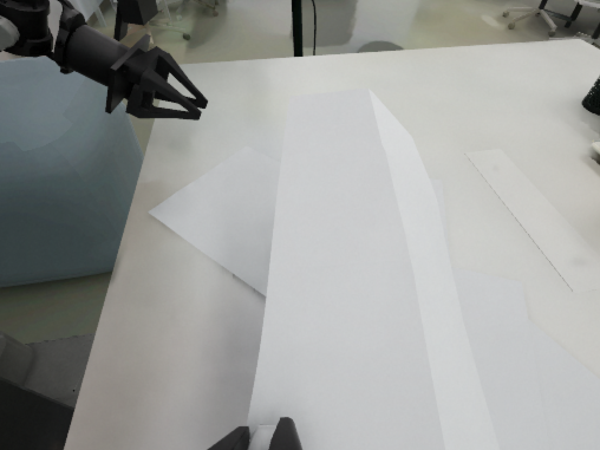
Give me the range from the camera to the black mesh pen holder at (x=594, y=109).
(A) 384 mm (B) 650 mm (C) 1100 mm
(B) 650 mm
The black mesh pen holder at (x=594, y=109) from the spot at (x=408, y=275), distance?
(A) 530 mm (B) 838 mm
(B) 838 mm
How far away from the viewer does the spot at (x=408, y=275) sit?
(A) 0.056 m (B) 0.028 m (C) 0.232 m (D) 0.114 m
(D) 0.114 m
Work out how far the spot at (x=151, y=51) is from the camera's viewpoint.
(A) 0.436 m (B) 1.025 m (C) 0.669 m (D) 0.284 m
(A) 0.436 m
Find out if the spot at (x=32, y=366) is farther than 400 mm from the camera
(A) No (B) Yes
(B) Yes
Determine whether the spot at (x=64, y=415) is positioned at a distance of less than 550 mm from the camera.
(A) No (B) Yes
(A) No
